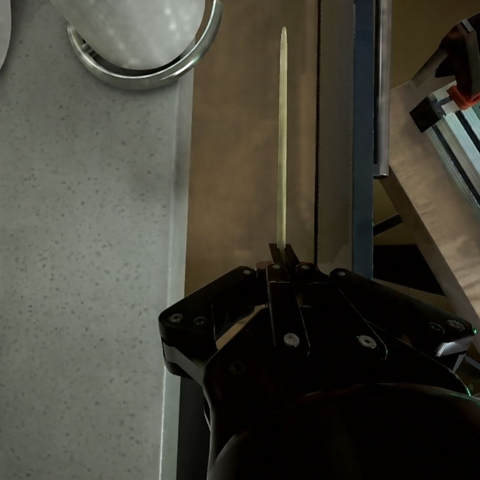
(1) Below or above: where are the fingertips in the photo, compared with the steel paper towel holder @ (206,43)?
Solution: Below.
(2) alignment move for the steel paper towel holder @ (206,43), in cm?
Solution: 5.9 cm left; 16.0 cm up.
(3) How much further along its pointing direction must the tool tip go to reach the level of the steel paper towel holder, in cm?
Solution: 6.4 cm.
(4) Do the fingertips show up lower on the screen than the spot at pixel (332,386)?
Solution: No.
